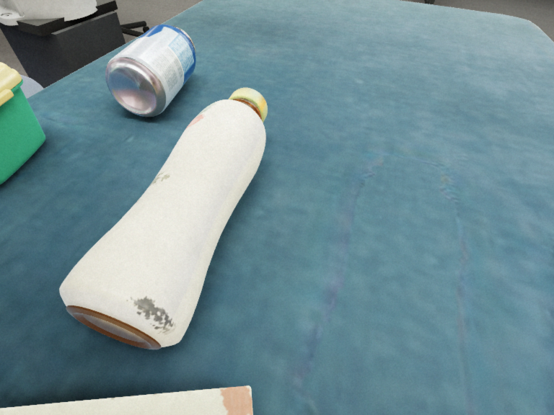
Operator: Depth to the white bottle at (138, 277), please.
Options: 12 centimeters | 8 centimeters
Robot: 12 centimeters
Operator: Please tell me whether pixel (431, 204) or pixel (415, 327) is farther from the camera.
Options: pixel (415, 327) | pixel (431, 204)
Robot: pixel (431, 204)
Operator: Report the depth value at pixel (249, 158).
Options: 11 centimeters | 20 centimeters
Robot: 20 centimeters
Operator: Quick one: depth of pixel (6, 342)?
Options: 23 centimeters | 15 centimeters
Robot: 15 centimeters
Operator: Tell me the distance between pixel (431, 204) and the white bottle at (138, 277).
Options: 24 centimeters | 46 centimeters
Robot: 24 centimeters
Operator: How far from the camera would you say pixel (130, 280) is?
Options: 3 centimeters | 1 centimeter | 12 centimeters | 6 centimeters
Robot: 12 centimeters
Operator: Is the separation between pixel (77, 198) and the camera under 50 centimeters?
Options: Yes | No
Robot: Yes
